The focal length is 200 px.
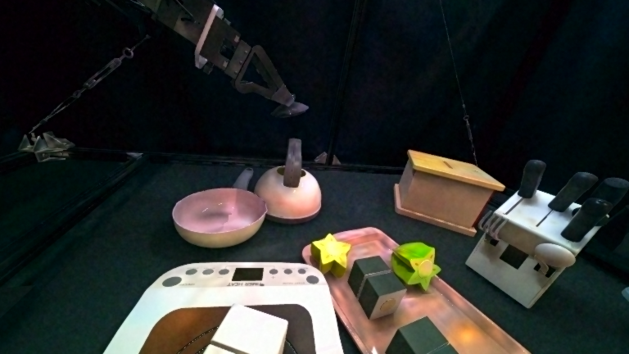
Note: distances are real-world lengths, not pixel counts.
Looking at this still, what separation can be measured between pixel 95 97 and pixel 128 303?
1.391 ft

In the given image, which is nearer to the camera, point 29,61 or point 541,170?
point 541,170

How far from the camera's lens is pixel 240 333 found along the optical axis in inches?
4.25

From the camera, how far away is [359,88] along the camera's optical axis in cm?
51.8

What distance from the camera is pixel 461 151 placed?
0.72 m

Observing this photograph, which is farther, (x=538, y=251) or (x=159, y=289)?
(x=538, y=251)

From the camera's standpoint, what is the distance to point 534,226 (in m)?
0.22

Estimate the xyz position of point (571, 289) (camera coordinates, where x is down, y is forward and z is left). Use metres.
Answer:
(0.167, 0.290, -0.381)

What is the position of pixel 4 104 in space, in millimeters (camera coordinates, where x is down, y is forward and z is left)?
(-122, 329, 522)

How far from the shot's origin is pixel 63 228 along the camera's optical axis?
23.2cm

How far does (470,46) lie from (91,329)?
890 millimetres

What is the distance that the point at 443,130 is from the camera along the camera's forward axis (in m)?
0.66

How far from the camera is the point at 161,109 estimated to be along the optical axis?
1.370 ft

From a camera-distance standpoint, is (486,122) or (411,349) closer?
(411,349)

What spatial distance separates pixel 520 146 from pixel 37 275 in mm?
1056

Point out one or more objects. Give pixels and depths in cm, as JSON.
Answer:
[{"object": "yellow star toy", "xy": [337, 254], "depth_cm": 23.0}, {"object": "toy frying pan", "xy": [237, 205], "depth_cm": 32.9}, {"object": "wooden box", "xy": [419, 185], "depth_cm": 38.6}, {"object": "dark green sushi slice", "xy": [389, 297], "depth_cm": 18.9}, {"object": "toy knife", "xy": [577, 227], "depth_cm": 18.9}]

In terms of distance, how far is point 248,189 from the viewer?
0.40 metres

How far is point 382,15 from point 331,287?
0.58 metres
